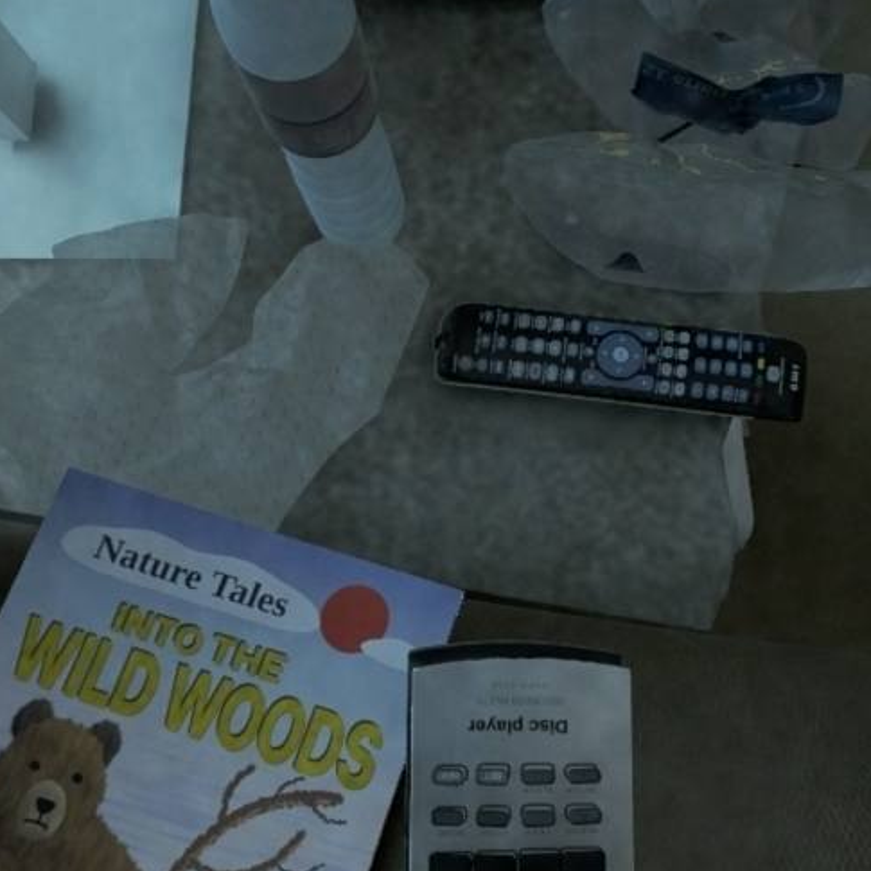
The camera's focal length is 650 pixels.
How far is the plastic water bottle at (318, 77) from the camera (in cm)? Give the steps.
Actual span ≈ 5.2 cm
Opposite edges: (253, 100), (367, 60)
Apparent span = √((367 − 253)² + (100 − 60)²) = 121 px
Depth = focal length × actual span / apparent span = 650 × 5.2 / 121 = 27.9 cm
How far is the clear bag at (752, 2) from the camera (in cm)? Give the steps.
Actual span ≈ 10.8 cm
Opposite edges: (671, 4), (854, 0)
Apparent span = √((854 − 671)² + (4 − 0)²) = 183 px
Depth = focal length × actual span / apparent span = 650 × 10.8 / 183 = 38.4 cm
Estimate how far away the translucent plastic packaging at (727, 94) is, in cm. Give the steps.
Actual span ≈ 19.7 cm
Opposite edges: (543, 3), (858, 159)
Apparent span = √((858 − 543)² + (159 − 3)²) = 352 px
Depth = focal length × actual span / apparent span = 650 × 19.7 / 352 = 36.4 cm
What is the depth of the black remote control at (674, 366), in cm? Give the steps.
Actual span ≈ 20.7 cm
Opposite edges: (434, 339), (806, 382)
Apparent span = √((806 − 434)² + (382 − 339)²) = 374 px
Depth = focal length × actual span / apparent span = 650 × 20.7 / 374 = 36.0 cm
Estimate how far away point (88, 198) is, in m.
0.403
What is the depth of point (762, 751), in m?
0.240
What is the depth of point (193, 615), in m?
0.233
